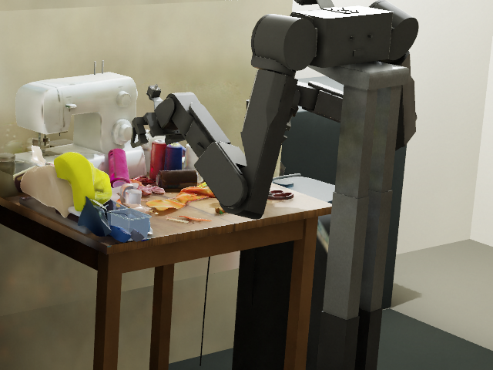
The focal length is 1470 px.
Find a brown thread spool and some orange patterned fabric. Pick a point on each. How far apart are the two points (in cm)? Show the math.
Brown thread spool: at (187, 175), depth ≈ 407.0 cm
Orange patterned fabric: at (188, 192), depth ≈ 400.7 cm
Difference in the image plane ≈ 4.7 cm
Depth difference = 407.0 − 400.7 = 6.3 cm
Straight-line distance = √(difference in the image plane² + depth difference²) = √(4.7² + 6.3²) = 7.9 cm
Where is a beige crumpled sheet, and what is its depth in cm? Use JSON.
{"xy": [52, 193], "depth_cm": 368.2}
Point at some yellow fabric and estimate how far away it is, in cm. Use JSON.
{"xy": [95, 186], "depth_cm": 363.7}
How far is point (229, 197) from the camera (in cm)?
333.1
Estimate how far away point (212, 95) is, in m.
4.635
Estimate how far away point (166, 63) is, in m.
4.482
